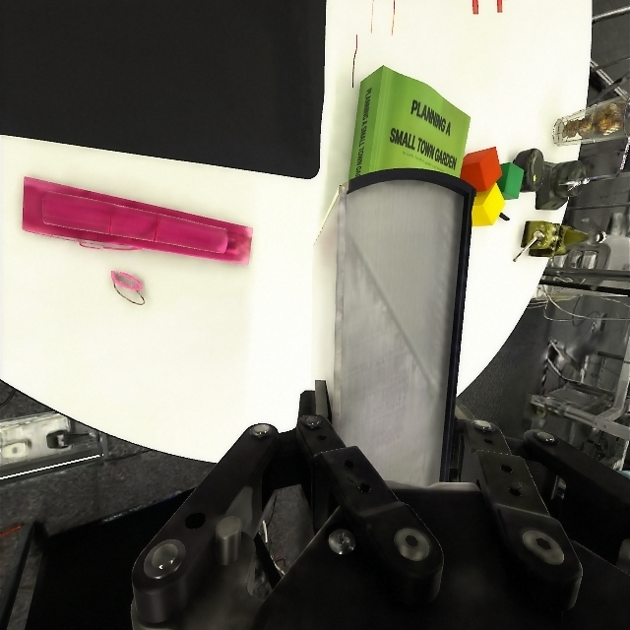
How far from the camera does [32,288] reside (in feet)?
0.914

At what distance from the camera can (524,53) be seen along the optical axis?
1.894 ft

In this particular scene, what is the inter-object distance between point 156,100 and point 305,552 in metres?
0.374

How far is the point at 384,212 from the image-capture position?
11.2 cm

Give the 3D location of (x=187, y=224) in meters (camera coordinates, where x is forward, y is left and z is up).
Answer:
(0.311, 0.126, 0.089)

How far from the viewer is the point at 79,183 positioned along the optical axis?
11.10 inches

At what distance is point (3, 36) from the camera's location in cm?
24.1

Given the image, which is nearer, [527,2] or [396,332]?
[396,332]

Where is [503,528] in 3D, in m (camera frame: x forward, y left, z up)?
(0.065, -0.039, -0.044)

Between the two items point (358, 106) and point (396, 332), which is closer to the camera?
point (396, 332)

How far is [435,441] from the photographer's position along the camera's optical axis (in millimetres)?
126

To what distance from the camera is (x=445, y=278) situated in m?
0.116

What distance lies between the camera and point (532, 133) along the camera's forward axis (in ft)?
2.092

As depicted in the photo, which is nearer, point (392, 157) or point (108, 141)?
point (108, 141)

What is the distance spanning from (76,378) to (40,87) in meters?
0.254

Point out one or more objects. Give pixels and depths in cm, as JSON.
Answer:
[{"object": "small olive green vice", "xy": [549, 238], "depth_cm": 65.4}, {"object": "clear glass", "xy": [609, 116], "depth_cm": 58.9}, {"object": "dark book", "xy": [408, 392], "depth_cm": 12.2}]

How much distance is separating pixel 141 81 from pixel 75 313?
22.5cm

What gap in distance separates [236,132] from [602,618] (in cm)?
40.5
